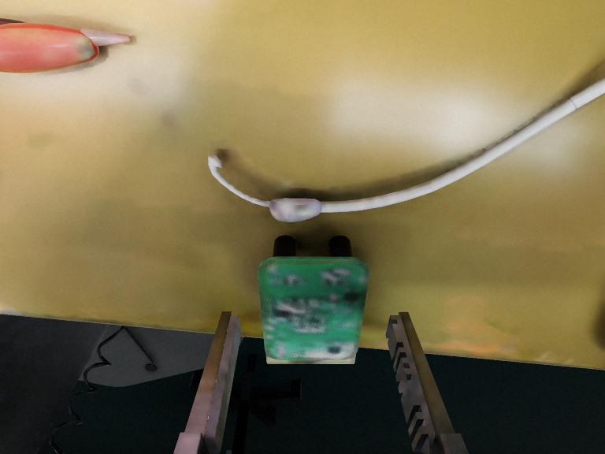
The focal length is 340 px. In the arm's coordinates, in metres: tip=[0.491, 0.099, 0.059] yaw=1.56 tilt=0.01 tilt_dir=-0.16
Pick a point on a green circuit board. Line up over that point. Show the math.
Green circuit board: pixel (325, 295)
Going straight down, the gripper lands at: (314, 311)
Offset right in the picture ≈ 0.004 m
Offset up in the picture ≈ 0.009 m
Picture right, in the arm's axes = (cos(yaw), sin(yaw)) = (cos(1.56), sin(1.56)) = (0.011, 1.000)
Picture up, in the arm's axes = (-sin(yaw), cos(yaw)) = (-1.000, 0.011)
Move = offset right × picture right + offset up × picture up = 0.004 × (0.011, 1.000) + 0.009 × (-1.000, 0.011) = (-0.009, 0.004) m
Goal = tip + move = (0.491, 0.099) + (-0.009, 0.004) = (0.482, 0.103) m
Distance to move = √((-0.009)² + 0.004²) = 0.010 m
Already lined up (within 0.02 m)? 0.010 < 0.02, so yes
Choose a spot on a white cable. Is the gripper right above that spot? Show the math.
White cable: pixel (278, 210)
Going straight down, the gripper lands at: (314, 311)
Offset right in the picture ≈ -0.013 m
Offset up in the picture ≈ 0.042 m
Picture right, in the arm's axes = (cos(yaw), sin(yaw)) = (cos(1.56), sin(1.56)) = (0.011, 1.000)
Picture up, in the arm's axes = (-sin(yaw), cos(yaw)) = (-1.000, 0.011)
Move = offset right × picture right + offset up × picture up = -0.013 × (0.011, 1.000) + 0.042 × (-1.000, 0.011) = (-0.042, -0.013) m
Goal = tip + move = (0.491, 0.099) + (-0.042, -0.013) = (0.449, 0.086) m
Distance to move = √((-0.042)² + (-0.013)²) = 0.044 m
Lined up (within 0.02 m)? 0.044 ≥ 0.02, so no
